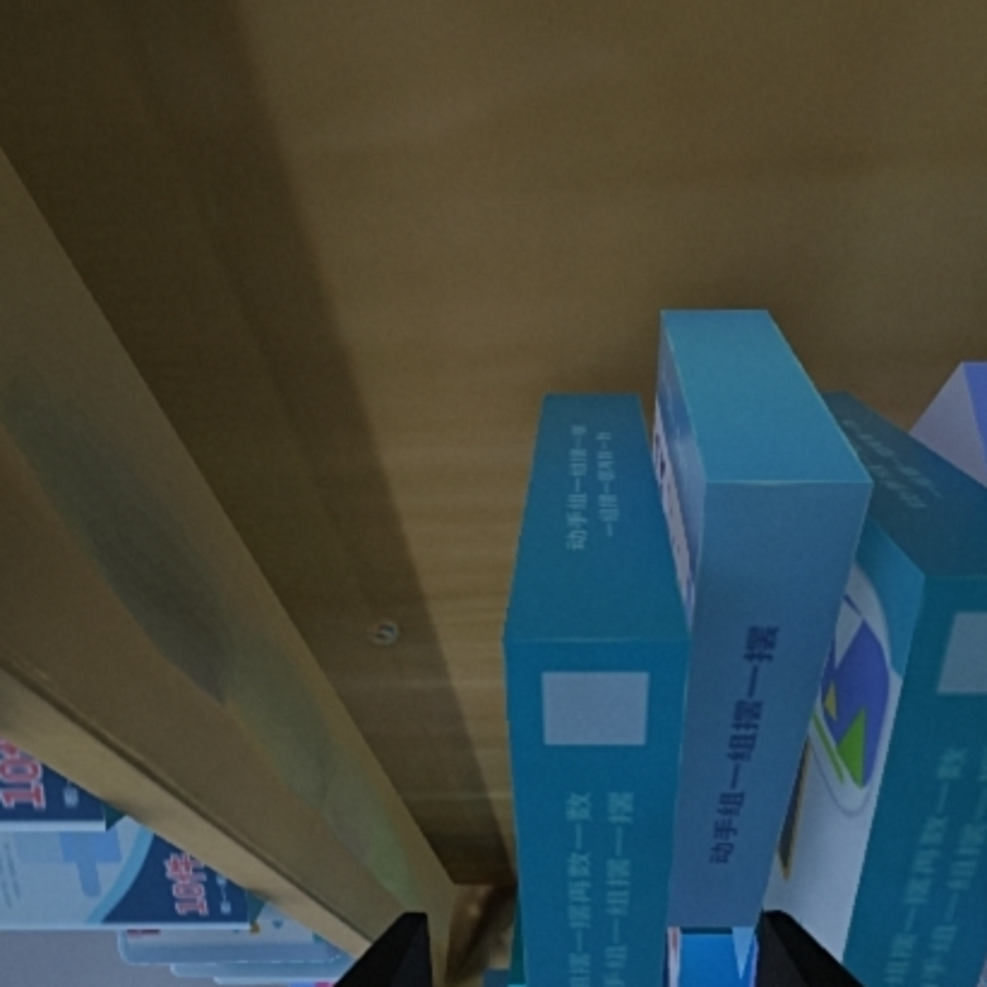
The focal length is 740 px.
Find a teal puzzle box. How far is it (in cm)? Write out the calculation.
Location: (589, 820)
Opposite edges: (509, 743), (681, 743)
Size in pixels = 681 - 509 = 172 px
Physical size: about 2.6 cm
Distance from the camera = focal length * physical size / size in pixels = 740 * 2.6 / 172 = 11.2 cm
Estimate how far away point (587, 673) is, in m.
0.104
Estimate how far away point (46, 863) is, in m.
0.316
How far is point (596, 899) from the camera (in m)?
0.128
